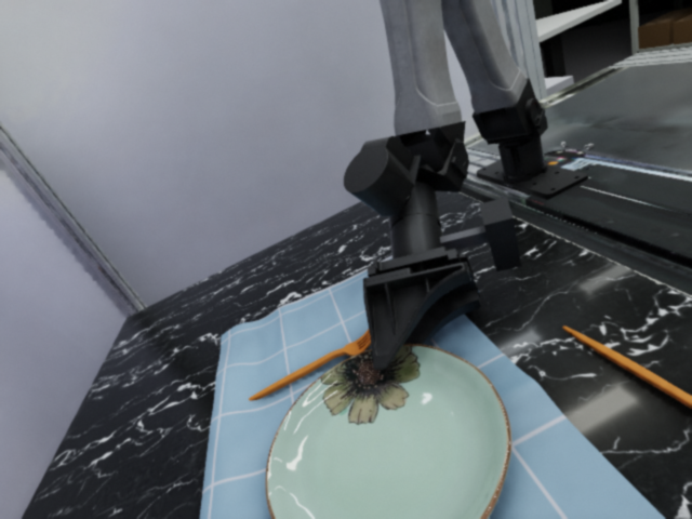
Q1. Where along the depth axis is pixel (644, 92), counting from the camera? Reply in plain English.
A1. Estimated at 744 mm.

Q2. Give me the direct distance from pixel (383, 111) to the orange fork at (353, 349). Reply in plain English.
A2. About 633 mm apart.

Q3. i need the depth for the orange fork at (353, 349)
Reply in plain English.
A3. Depth: 446 mm.

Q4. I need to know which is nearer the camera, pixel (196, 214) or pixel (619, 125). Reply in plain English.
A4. Pixel (619, 125), it seems.

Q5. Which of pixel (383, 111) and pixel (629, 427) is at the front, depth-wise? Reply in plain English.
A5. Pixel (629, 427) sits closer.

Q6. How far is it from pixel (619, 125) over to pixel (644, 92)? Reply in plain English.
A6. It's about 155 mm.

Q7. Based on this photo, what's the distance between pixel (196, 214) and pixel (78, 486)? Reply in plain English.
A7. I get 563 mm.

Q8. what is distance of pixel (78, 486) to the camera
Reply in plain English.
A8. Pixel (78, 486) sits about 444 mm away.

